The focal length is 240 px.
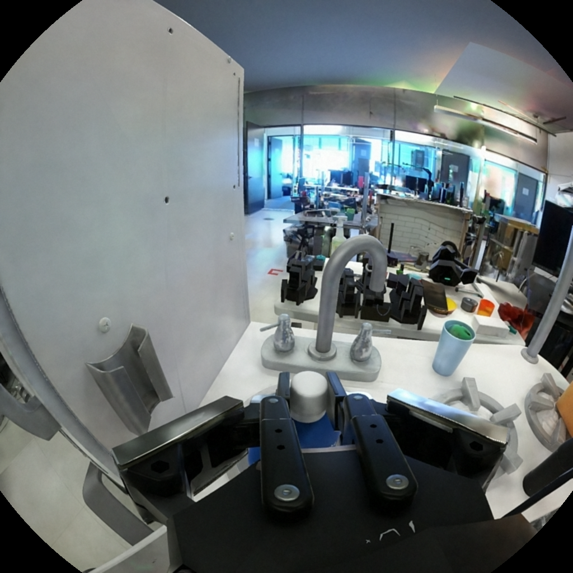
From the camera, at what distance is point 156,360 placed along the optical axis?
144 mm

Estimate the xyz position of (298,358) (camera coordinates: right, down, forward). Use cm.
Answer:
(1.5, 8.9, 29.1)

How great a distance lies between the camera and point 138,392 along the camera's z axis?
0.143 meters

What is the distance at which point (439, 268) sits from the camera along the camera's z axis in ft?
3.404

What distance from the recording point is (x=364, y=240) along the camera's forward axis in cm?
24.8

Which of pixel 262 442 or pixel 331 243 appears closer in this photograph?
pixel 262 442

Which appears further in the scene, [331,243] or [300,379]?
[331,243]

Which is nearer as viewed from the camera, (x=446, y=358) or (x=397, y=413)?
(x=397, y=413)

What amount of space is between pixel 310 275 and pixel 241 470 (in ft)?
3.030

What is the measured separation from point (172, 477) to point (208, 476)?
3.5 cm

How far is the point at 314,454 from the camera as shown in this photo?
0.064m

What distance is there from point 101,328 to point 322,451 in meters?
0.132

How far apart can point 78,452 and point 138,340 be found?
1.410 m

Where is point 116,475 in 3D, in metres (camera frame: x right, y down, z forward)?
(-0.128, 0.143, 0.111)

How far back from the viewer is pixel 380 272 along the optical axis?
28.5 cm

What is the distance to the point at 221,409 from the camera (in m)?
0.085

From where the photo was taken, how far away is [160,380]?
5.78 inches

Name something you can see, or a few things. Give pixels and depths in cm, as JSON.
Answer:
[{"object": "tap spout", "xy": [328, 284], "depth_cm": 24.9}, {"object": "light blue cup", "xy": [443, 358], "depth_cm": 25.9}, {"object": "tap knob", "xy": [364, 336], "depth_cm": 26.8}]
